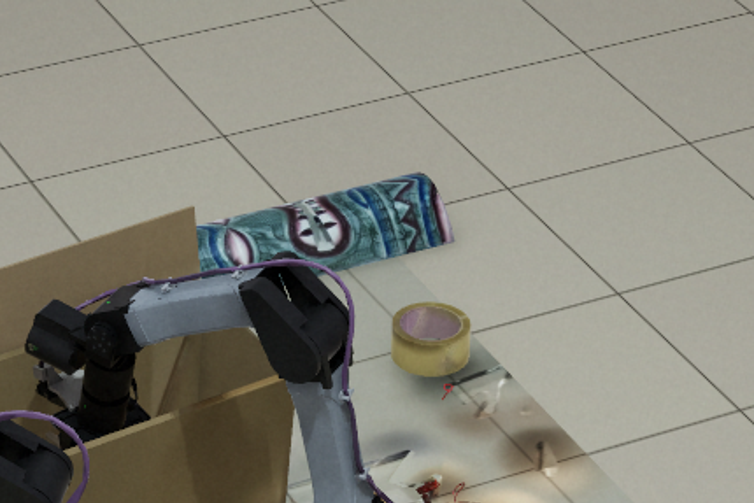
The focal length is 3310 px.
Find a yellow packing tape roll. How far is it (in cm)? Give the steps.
Position in the image: (455, 339)
Opposite edges: (391, 339), (469, 339)
Span in pixels = 469 - 391 = 78 px
Physical span ≈ 10.1 cm
Depth = focal length * physical span / span in pixels = 3310 * 10.1 / 78 = 428.6 cm
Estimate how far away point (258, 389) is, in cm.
389.7
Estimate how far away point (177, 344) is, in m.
4.087
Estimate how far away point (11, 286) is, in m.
3.916
